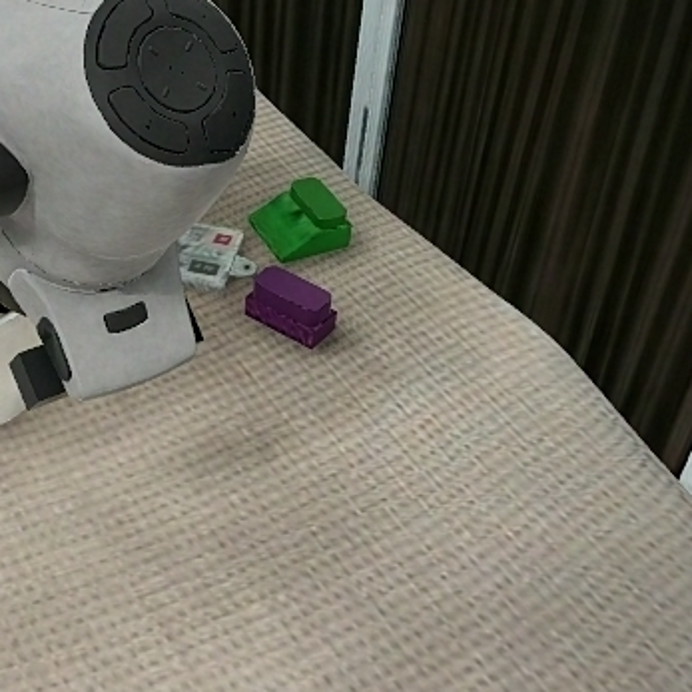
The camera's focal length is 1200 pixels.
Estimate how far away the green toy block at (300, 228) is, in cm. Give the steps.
True span: about 7.2 cm
Edges: (271, 252), (339, 199)
Span in the image = sqrt((339 - 271)^2 + (252 - 199)^2) = 86 px
Distance = focal length * true span / span in the image = 1200 * 7.2 / 86 = 100.5 cm
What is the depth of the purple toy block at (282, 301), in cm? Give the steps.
True span: about 7.0 cm
Edges: (253, 286), (334, 328)
Span in the image = sqrt((334 - 253)^2 + (328 - 286)^2) = 91 px
Distance = focal length * true span / span in the image = 1200 * 7.0 / 91 = 92.3 cm
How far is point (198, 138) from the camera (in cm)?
42.8
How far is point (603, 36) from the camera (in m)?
1.121
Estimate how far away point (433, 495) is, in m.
0.803
